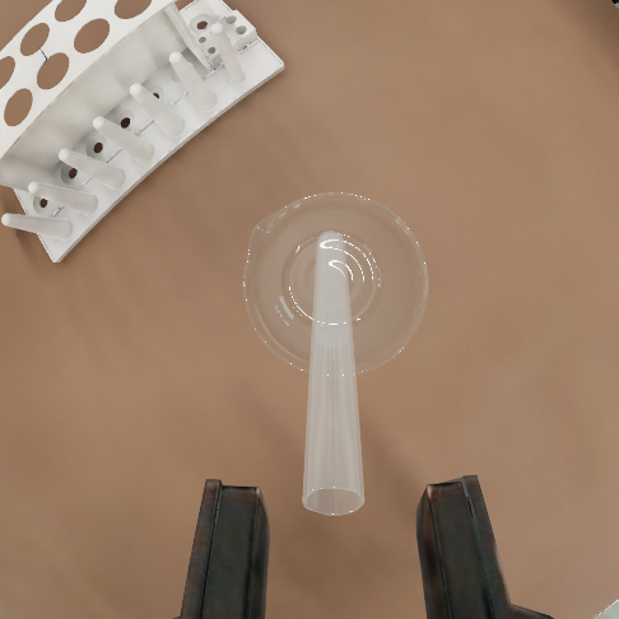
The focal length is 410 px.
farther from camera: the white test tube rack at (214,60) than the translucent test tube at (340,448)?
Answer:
Yes
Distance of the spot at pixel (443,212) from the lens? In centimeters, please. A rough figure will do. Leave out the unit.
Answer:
26
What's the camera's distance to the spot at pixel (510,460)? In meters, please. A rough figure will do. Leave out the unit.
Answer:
0.27
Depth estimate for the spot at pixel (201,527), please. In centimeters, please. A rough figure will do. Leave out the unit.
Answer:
9
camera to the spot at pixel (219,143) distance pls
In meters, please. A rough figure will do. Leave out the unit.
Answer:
0.26
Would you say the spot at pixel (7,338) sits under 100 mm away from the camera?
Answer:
No
